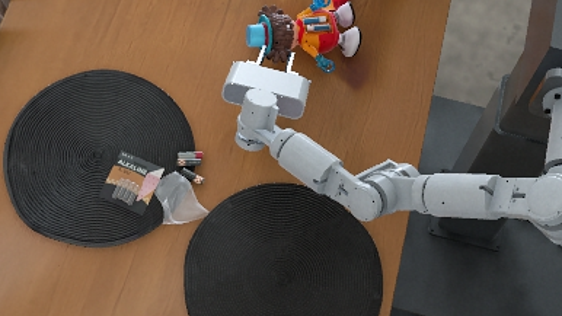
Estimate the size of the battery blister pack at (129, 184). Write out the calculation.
Physical size: about 10.5 cm
Endpoints: (120, 205), (142, 159)
Apparent size = sqrt((142 - 120)^2 + (205 - 159)^2) = 51 px
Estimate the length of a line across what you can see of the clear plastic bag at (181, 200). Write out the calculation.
Physical size: about 10.9 cm
Endpoints: (173, 171), (187, 222)
Apparent size = sqrt((187 - 173)^2 + (222 - 171)^2) = 53 px
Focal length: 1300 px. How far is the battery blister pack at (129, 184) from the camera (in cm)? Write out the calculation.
Distance = focal length * physical size / apparent size = 1300 * 10.5 / 51 = 267.6 cm
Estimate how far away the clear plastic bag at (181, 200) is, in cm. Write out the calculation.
Distance = focal length * physical size / apparent size = 1300 * 10.9 / 53 = 267.4 cm
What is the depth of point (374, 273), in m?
2.552
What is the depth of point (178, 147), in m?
2.666
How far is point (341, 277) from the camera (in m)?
2.548
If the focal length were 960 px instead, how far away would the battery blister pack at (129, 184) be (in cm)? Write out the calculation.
Distance = focal length * physical size / apparent size = 960 * 10.5 / 51 = 197.6 cm
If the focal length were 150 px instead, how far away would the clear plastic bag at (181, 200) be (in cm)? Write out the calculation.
Distance = focal length * physical size / apparent size = 150 * 10.9 / 53 = 30.8 cm
